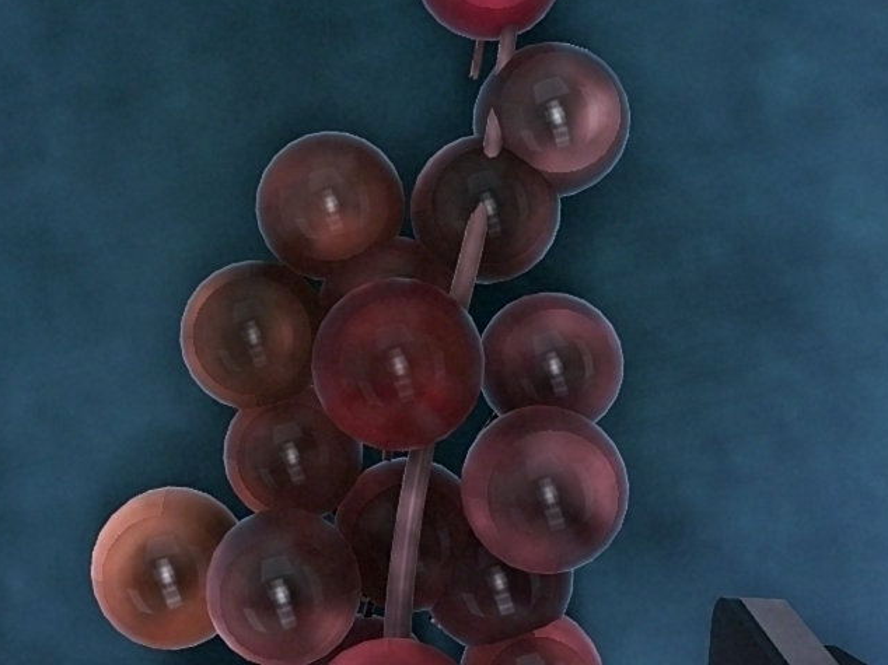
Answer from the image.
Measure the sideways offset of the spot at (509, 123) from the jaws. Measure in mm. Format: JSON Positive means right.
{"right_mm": 21}

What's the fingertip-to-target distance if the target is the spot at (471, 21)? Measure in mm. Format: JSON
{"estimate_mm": 79}

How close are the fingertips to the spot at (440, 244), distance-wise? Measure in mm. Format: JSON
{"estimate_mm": 50}

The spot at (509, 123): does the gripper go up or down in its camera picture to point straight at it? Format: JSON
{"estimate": "up"}

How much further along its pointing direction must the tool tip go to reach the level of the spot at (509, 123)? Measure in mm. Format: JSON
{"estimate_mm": 17}

